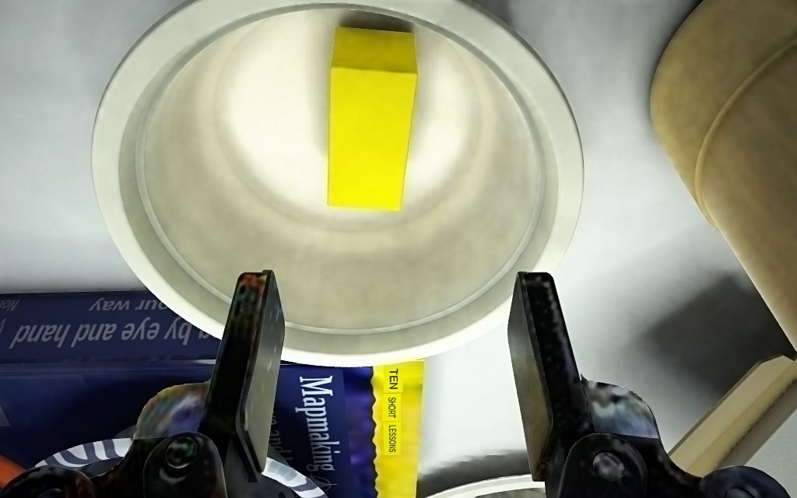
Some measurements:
- the long yellow block at <369, 126> L-R distance from jaws: Left 9 millimetres
- finger-to-spot at pixel <588, 333> gap: 228 millimetres
- sideways move to the spot at pixel <121, 225>: Left 89 millimetres
- the spot at pixel <47, 177> side relative to gripper (left/right): Left
- the spot at pixel <47, 177> forward separation from fingertips along the gripper's axis: 112 millimetres
- the long yellow block at <369, 126> offset from fingertips along pointing direction: 84 millimetres
